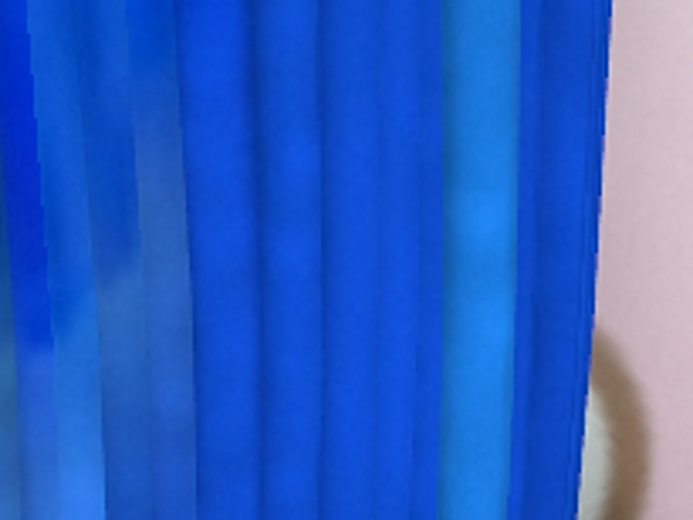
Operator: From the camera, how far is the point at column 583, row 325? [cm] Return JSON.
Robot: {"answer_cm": 10.0}
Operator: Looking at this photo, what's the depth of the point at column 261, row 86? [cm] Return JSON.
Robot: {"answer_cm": 8.7}
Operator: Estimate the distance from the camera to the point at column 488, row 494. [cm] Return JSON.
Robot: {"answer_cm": 9.2}
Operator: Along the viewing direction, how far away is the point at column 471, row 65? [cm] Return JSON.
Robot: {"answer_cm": 8.6}
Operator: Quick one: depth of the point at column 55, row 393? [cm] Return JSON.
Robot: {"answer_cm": 8.9}
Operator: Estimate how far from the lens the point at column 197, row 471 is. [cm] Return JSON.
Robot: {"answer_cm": 9.0}
